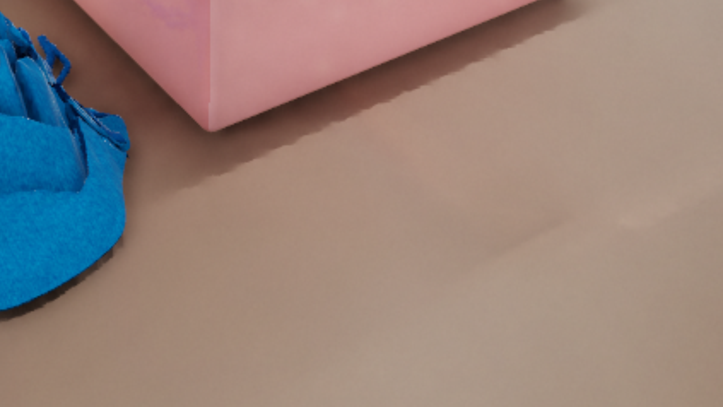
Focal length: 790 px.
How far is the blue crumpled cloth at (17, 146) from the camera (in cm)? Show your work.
Actual size ≈ 12.5 cm
Endpoints: (10, 309), (23, 29)
Apparent size = √((23 - 10)² + (309 - 29)²) = 280 px
Depth = focal length × actual size / apparent size = 790 × 12.5 / 280 = 35.3 cm
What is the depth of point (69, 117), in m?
0.373
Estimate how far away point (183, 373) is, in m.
0.313
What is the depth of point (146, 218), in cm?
36.7
